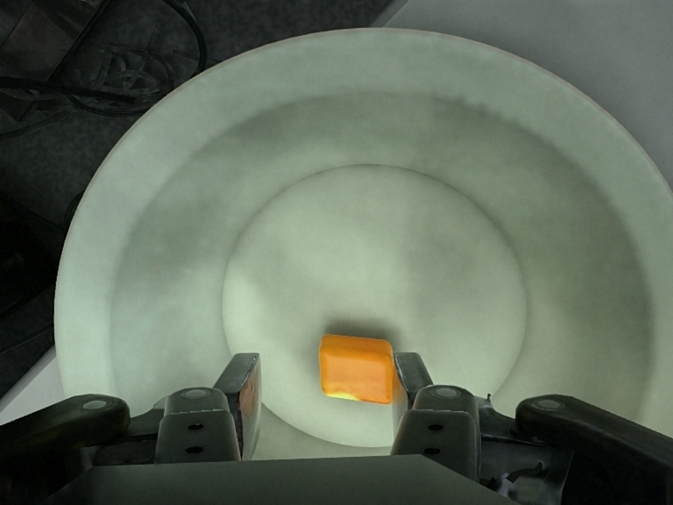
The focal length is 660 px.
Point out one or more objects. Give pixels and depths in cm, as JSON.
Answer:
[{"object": "small orange block", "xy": [343, 369], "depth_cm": 18.7}]

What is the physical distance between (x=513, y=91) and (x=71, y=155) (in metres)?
0.906

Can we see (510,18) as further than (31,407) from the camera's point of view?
No

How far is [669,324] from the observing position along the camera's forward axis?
0.502 ft

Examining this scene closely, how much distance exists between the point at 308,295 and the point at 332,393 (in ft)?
0.095

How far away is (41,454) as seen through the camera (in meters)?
0.109

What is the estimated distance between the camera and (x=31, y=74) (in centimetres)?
84.5

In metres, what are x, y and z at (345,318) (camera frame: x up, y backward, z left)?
(-0.020, -0.196, -0.003)

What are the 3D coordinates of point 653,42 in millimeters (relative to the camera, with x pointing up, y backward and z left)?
(55, -174, -83)

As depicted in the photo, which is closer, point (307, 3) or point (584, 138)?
point (584, 138)

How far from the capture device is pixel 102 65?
0.882 meters

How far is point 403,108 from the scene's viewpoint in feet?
0.483

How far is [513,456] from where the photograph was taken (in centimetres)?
12.1

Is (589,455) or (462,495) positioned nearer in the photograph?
(462,495)

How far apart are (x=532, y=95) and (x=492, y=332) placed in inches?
3.13

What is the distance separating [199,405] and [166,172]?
0.055 metres

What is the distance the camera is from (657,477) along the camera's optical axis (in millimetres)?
97

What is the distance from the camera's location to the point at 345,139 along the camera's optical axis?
0.170 metres
